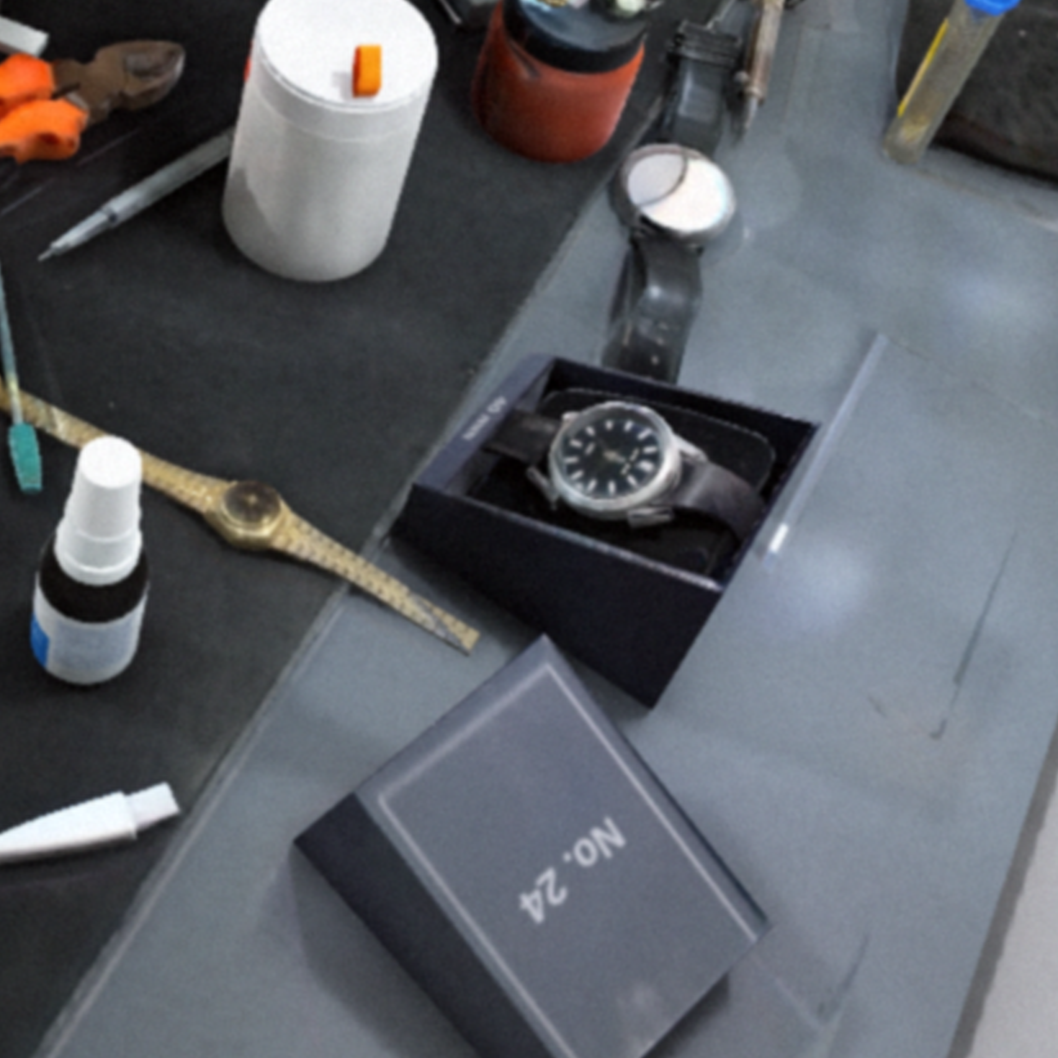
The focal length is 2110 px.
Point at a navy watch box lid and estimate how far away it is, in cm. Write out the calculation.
Location: (523, 791)
Edges: (417, 736), (663, 1035)
Apparent size = √((663 − 417)² + (1035 − 736)²) = 387 px
True size ≈ 11.0 cm
Distance = focal length × true size / apparent size = 2110 × 11.0 / 387 = 60.0 cm
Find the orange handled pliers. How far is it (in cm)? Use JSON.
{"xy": [29, 129], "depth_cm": 79.2}
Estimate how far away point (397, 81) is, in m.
0.726
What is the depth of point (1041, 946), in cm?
64.3
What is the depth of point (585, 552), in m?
0.676
